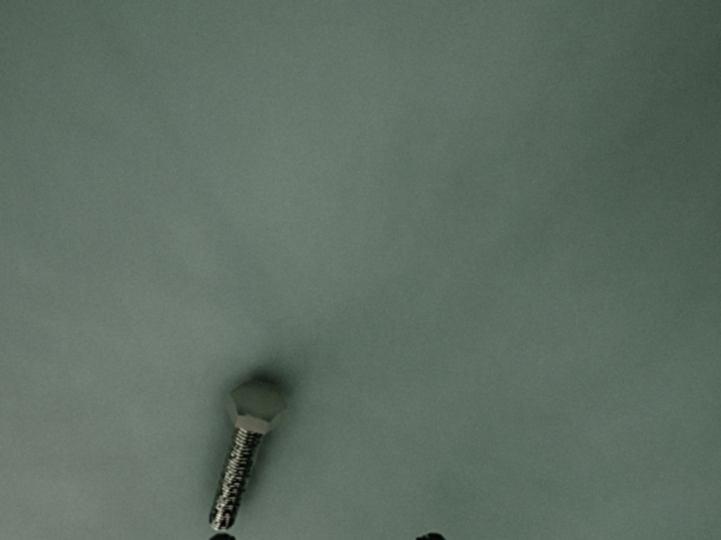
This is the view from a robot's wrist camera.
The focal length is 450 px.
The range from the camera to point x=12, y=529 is 0.163 m.
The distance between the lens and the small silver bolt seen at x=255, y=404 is 0.132 m.
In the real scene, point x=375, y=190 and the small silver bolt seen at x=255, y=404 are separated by 0.071 m, point to point.
